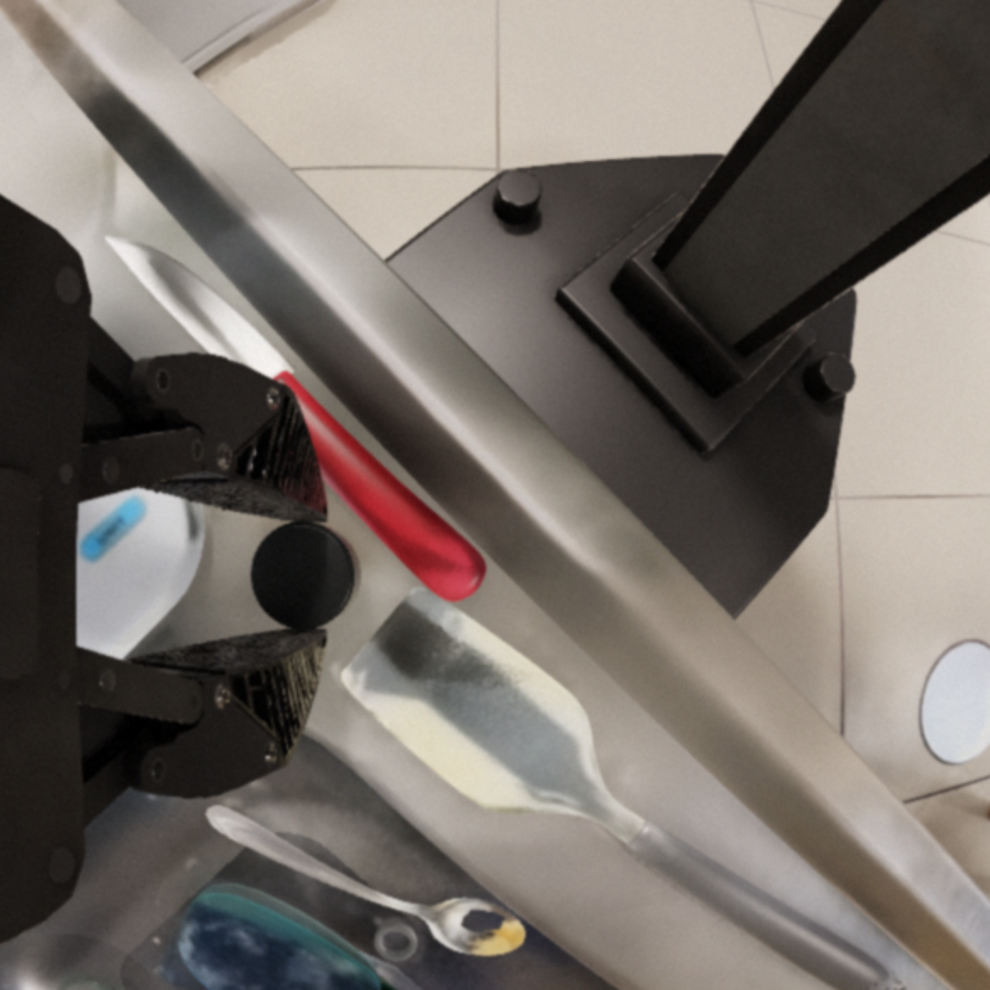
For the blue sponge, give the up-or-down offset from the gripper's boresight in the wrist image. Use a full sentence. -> Viewed through the wrist-mounted camera, the blue sponge is displaced vertically from the gripper's boresight by 7.6 in down.
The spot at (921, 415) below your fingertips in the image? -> No.
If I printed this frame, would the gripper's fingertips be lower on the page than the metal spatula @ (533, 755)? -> No.
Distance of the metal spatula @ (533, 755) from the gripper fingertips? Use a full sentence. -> The metal spatula sits 3.5 in from the gripper's fingertips.
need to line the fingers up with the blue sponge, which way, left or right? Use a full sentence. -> The lateral correction needed for the blue sponge is to the left.
